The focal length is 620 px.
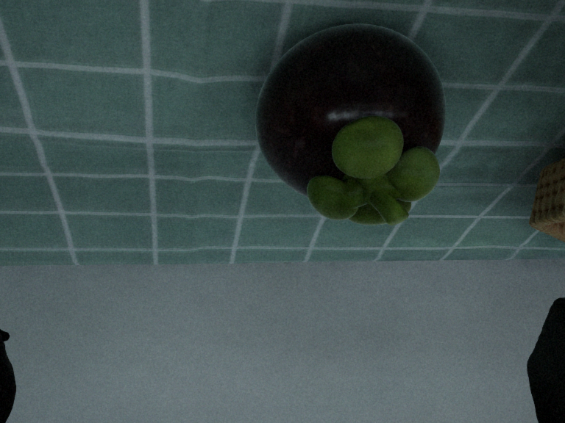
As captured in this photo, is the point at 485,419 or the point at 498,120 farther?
the point at 485,419

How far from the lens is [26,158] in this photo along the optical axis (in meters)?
0.27

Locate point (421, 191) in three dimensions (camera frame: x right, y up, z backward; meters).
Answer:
(0.042, 0.006, -0.188)

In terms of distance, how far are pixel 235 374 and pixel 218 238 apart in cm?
8.0

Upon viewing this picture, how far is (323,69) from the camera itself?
0.610 ft

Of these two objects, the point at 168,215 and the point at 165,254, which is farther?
the point at 165,254

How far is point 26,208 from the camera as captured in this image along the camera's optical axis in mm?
313

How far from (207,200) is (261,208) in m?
0.03

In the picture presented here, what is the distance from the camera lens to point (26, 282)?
0.37m

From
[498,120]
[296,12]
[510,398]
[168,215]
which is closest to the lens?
[296,12]

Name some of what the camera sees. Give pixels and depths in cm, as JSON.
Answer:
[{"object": "dark purple mangosteen fruit", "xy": [340, 126], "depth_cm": 18.5}]

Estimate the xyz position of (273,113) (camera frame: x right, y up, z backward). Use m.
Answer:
(-0.003, 0.031, -0.196)

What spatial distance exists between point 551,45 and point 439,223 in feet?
0.50

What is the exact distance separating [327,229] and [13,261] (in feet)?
0.61

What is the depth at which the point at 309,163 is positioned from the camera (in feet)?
0.64

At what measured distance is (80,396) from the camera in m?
0.34

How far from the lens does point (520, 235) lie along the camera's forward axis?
0.39 m

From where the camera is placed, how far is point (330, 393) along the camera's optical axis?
1.195 ft
